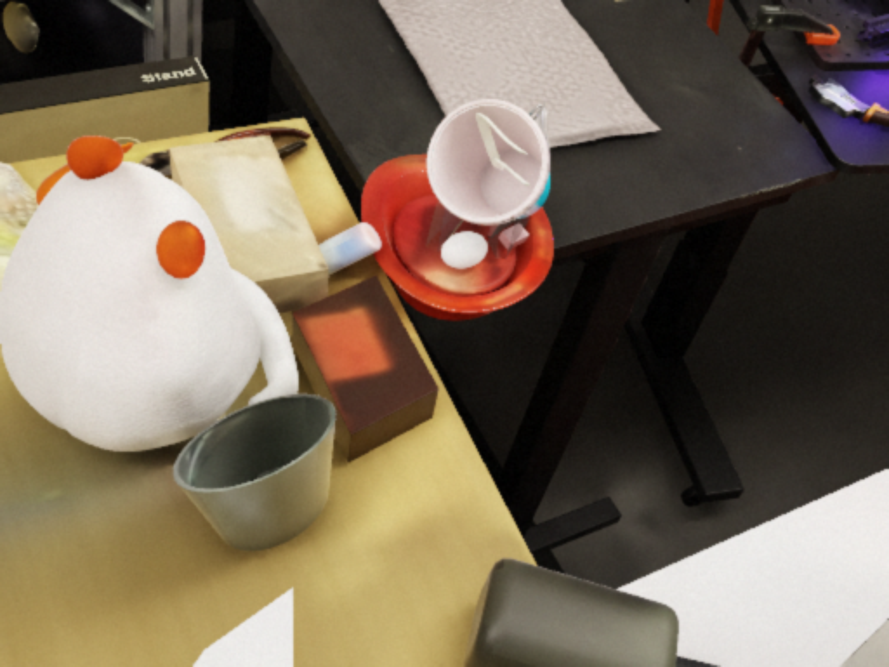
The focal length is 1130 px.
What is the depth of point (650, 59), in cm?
126.1
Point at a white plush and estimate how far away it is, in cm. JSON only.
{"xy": [167, 316], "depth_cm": 68.8}
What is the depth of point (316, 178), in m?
1.015
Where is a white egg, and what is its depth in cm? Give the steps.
Pixel: (476, 247)
Edges: (441, 255), (487, 244)
Size in pixels = sqrt((487 - 441)^2 + (255 - 244)^2) = 47 px
Actual size: about 4.1 cm
Distance from the camera = focal length * actual size / size in pixels = 1130 * 4.1 / 47 = 98.6 cm
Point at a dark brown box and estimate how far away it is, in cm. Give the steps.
Pixel: (368, 353)
Edges: (329, 297), (398, 435)
Size in pixels = sqrt((398 - 329)^2 + (435 - 297)^2) = 154 px
Actual size: about 11.9 cm
Distance from the camera = focal length * actual size / size in pixels = 1130 * 11.9 / 154 = 87.3 cm
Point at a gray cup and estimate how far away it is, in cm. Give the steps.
Pixel: (264, 506)
Edges: (206, 518), (334, 415)
Size in pixels = sqrt((334 - 206)^2 + (518 - 415)^2) = 164 px
Actual size: about 10.2 cm
Distance from the camera = focal length * actual size / size in pixels = 1130 * 10.2 / 164 = 70.3 cm
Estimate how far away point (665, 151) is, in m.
1.165
